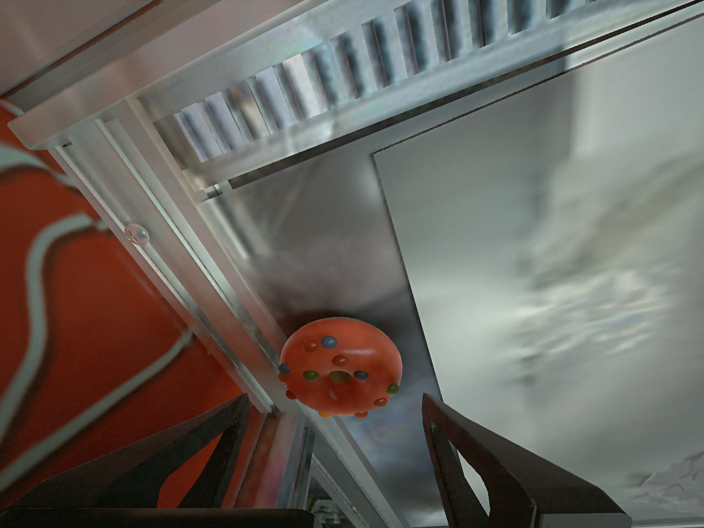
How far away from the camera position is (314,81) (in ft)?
0.29

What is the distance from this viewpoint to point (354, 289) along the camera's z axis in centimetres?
12.7

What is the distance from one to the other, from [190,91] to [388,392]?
0.521 ft

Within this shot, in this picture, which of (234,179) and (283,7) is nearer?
(283,7)

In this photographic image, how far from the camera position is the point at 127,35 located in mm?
89

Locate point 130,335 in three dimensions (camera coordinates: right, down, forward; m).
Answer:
(-0.110, 0.036, 0.120)

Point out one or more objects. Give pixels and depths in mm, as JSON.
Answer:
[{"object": "red spotted toy", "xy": [328, 368], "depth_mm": 120}]

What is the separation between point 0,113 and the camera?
0.319 feet

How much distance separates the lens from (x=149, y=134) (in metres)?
0.10

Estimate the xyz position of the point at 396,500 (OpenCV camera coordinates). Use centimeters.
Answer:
(4.5, 23.9, 24.2)

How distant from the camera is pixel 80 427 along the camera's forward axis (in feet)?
0.31

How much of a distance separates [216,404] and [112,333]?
0.08 metres

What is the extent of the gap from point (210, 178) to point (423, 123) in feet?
0.30

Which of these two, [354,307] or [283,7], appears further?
[354,307]

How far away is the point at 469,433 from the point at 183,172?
0.15 meters

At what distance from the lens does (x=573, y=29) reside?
0.08m

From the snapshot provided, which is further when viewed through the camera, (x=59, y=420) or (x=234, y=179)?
(x=234, y=179)

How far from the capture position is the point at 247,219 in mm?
112
